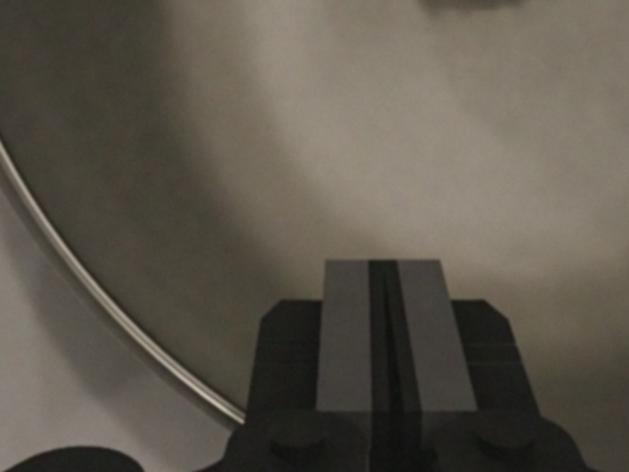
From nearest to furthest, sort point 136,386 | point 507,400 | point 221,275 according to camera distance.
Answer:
point 507,400 < point 221,275 < point 136,386

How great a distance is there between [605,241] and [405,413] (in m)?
0.169

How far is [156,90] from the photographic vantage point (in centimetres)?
25.3

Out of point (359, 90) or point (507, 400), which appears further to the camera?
point (359, 90)

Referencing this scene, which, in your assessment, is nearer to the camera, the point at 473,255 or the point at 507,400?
the point at 507,400

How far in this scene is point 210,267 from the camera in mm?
235

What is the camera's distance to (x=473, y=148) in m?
0.271

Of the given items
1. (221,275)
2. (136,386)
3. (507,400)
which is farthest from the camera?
(136,386)

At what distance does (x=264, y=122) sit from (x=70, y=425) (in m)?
0.077

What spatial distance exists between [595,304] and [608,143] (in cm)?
3.8

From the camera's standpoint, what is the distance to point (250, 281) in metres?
0.243

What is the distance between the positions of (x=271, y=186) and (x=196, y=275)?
40mm

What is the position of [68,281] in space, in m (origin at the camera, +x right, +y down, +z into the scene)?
(-0.034, 0.006, 0.171)

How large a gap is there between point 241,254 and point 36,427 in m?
0.058

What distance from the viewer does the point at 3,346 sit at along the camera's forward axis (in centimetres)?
26.0

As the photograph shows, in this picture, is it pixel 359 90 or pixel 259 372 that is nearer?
pixel 259 372

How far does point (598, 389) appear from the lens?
0.243 m

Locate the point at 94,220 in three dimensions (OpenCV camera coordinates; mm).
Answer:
(-36, -3, 198)

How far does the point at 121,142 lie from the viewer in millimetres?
235

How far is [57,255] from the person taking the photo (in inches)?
6.75

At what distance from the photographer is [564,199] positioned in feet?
0.888

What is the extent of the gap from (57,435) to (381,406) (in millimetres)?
162

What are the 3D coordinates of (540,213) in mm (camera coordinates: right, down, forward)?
(50, -5, 270)
